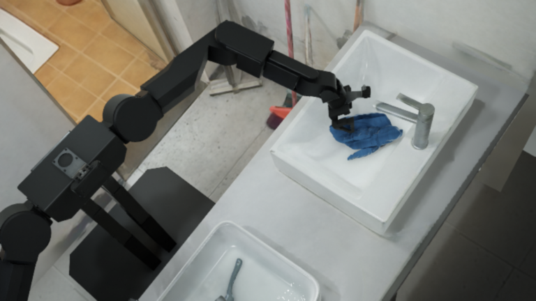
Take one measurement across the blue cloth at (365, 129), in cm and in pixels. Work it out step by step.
Actual size ≈ 16.6 cm
Endpoints: (343, 143), (387, 117)
Size in pixels = √((387 − 343)² + (143 − 117)²) = 51 px
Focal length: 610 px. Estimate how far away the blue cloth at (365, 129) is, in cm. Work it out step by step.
Depth = focal length × actual size ÷ size in pixels = 610 × 16.6 ÷ 51 = 198.5 cm
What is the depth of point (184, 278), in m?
1.789
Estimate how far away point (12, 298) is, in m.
1.534
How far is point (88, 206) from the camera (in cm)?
189.0
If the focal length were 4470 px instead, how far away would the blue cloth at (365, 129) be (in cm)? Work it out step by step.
Depth = focal length × actual size ÷ size in pixels = 4470 × 16.6 ÷ 51 = 1454.9 cm
